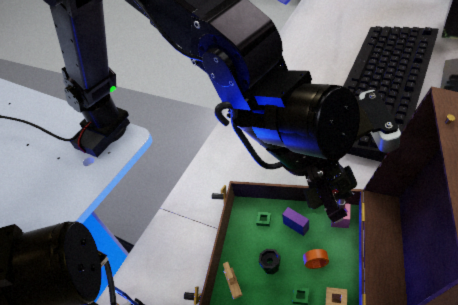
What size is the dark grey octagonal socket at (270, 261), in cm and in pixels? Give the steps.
Physical size ~ 3.3 cm
Edges: (270, 249), (270, 273)
Apparent size = 273 - 249 = 24 px
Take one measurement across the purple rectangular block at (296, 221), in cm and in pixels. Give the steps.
Physical size ~ 4.4 cm
Edges: (283, 213), (308, 229)
Apparent size = sqrt((308 - 283)**2 + (229 - 213)**2) = 30 px
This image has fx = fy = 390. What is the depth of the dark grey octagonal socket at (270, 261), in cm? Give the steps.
Distance = focal length * physical size / apparent size = 390 * 3.3 / 24 = 53.6 cm
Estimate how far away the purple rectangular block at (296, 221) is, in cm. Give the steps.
Distance = focal length * physical size / apparent size = 390 * 4.4 / 30 = 57.2 cm
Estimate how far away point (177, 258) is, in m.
0.578
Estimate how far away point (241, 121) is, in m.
0.372
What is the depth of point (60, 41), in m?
0.555
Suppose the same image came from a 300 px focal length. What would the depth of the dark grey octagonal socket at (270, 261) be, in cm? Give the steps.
Distance = focal length * physical size / apparent size = 300 * 3.3 / 24 = 41.2 cm
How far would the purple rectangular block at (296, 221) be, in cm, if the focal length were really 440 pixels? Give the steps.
Distance = focal length * physical size / apparent size = 440 * 4.4 / 30 = 64.5 cm
